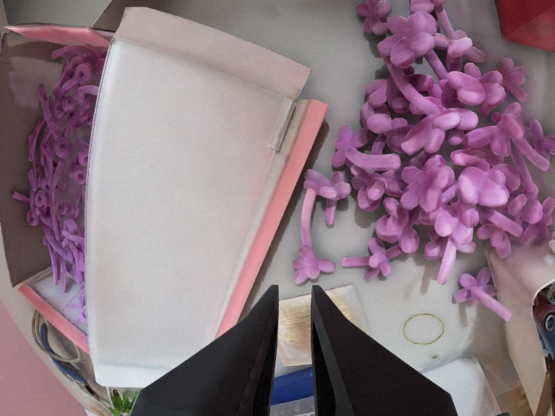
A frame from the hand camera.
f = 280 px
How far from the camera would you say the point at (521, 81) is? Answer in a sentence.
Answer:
From the viewpoint of this photo, the point at (521, 81) is 12.8 centimeters away.
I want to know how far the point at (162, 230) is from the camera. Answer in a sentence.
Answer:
The point at (162, 230) appears at a camera distance of 20.0 centimeters.
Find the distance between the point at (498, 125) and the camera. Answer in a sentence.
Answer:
The point at (498, 125) appears at a camera distance of 13.0 centimeters.
